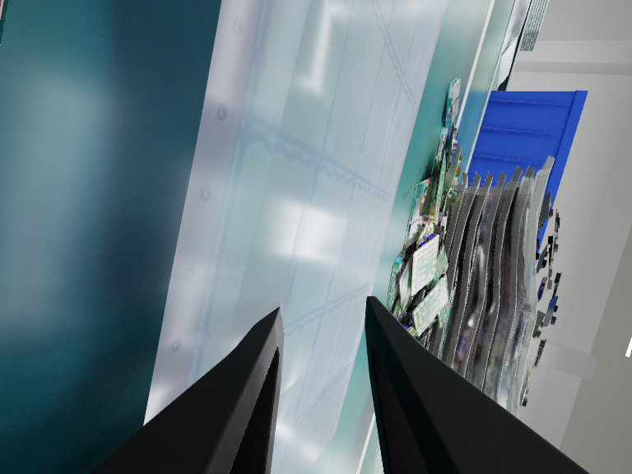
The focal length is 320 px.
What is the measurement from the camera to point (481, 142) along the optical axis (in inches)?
36.04

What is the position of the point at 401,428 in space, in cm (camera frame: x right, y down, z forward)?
(2.3, 5.2, 8.7)

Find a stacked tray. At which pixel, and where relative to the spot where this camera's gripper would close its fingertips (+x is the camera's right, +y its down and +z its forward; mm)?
(527,289), offset (278, 42, 309)

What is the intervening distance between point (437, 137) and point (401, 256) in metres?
0.13

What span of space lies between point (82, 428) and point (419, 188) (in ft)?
0.92

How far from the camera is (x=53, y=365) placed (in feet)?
0.18

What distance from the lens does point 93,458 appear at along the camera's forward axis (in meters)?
0.07

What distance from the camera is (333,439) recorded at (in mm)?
266

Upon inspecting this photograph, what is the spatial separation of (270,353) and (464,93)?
1.495 ft

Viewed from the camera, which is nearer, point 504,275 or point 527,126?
point 504,275

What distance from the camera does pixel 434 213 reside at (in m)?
0.30

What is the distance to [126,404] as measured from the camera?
70 mm

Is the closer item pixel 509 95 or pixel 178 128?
pixel 178 128

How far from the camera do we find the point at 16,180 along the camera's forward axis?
0.143 feet

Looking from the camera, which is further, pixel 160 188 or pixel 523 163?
pixel 523 163

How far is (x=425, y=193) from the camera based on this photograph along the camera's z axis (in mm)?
317

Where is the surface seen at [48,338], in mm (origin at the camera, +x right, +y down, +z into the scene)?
(-44, 17, 52)

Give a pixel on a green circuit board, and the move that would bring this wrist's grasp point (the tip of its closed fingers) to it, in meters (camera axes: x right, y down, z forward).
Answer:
[425, 314], offset (0.123, 0.062, 0.252)

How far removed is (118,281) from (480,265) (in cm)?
46.6
